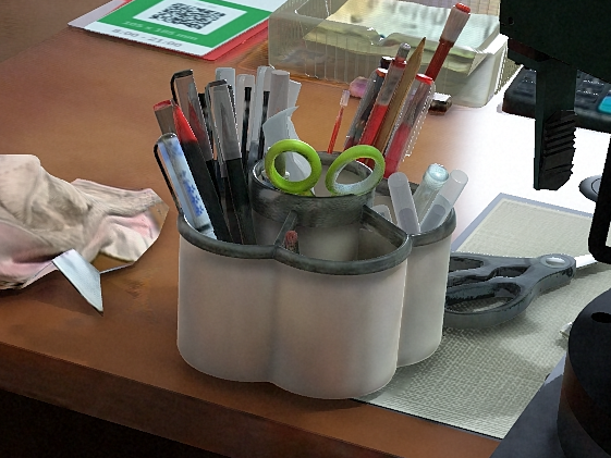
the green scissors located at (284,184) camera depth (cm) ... 105.1
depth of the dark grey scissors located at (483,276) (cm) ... 118.8
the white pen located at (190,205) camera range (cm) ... 105.8
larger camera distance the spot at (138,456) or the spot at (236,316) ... spot at (138,456)
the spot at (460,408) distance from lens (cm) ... 106.4
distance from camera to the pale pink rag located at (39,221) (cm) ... 115.5
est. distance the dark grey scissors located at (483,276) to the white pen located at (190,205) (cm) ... 21.7
